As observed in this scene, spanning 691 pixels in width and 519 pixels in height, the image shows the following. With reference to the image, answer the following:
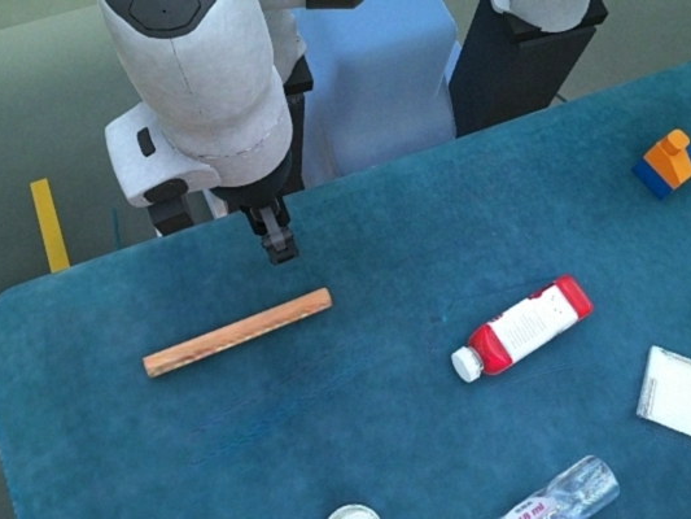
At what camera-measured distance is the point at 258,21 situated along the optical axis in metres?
0.386

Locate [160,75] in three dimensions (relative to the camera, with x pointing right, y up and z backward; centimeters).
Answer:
(-10.0, 9.9, -37.2)

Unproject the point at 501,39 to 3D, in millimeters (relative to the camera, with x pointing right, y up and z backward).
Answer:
(260, 368, -1139)

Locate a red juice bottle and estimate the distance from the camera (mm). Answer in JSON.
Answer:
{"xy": [490, 352], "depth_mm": 839}

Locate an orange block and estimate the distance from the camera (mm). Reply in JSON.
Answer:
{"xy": [677, 161], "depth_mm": 944}

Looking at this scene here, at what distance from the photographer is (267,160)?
482mm

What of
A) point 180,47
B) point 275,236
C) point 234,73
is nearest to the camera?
point 180,47

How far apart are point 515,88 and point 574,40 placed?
13.0 cm

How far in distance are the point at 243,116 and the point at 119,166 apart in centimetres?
11.3

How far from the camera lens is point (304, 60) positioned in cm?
101.0

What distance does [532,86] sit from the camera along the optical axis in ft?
3.995

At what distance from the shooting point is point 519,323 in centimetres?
85.2

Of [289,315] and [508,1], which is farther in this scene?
[508,1]

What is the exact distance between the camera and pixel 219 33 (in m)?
0.357

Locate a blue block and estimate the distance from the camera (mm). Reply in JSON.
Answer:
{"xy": [654, 184], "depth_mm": 993}

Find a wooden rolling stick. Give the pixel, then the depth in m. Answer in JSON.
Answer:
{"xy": [300, 312], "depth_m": 0.872}

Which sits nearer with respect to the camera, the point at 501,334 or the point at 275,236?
the point at 275,236

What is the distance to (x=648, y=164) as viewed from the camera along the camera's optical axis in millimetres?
979

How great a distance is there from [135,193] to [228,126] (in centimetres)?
9.3

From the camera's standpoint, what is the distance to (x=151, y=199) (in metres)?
0.486

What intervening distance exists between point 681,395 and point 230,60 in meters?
0.778
